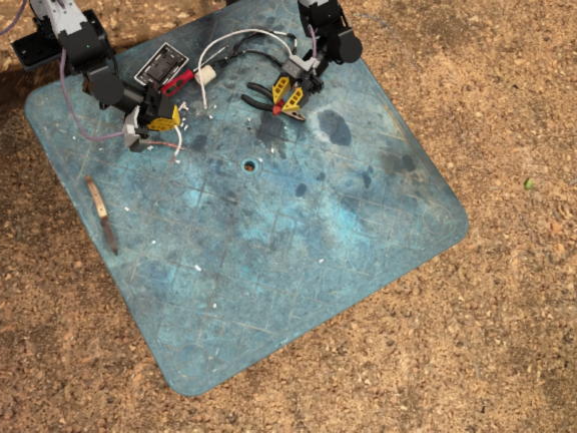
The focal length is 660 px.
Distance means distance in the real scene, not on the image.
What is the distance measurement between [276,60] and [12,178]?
1088 mm

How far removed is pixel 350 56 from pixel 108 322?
1223 mm

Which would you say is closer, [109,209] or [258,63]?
[109,209]

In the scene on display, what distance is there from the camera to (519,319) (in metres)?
2.319

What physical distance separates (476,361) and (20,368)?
4.920 feet

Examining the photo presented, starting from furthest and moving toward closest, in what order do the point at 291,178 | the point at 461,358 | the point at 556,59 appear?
the point at 556,59, the point at 461,358, the point at 291,178

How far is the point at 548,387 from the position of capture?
2.271m

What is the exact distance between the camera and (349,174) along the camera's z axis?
157.2cm

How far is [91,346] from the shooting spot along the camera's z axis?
2.096 m

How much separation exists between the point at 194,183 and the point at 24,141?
3.279 ft

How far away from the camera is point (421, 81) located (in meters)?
2.533

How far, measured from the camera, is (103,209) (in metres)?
1.452

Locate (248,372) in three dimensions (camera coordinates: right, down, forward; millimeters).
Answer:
(-129, 508, 2143)

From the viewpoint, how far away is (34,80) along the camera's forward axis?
2117 millimetres

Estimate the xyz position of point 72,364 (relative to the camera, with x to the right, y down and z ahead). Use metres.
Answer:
(-0.686, 0.469, 2.073)

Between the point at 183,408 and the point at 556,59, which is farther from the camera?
the point at 556,59

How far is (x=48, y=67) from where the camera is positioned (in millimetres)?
2068
